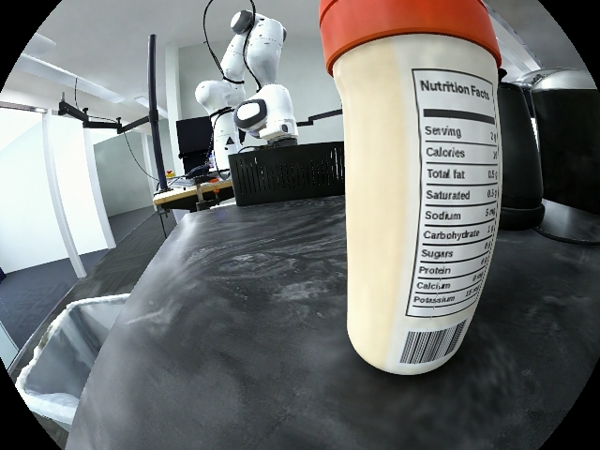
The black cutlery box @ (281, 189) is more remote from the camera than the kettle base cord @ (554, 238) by 12 in.
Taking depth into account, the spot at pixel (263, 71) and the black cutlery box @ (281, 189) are 18 in apart.
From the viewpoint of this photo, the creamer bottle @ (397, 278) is 3 in away.
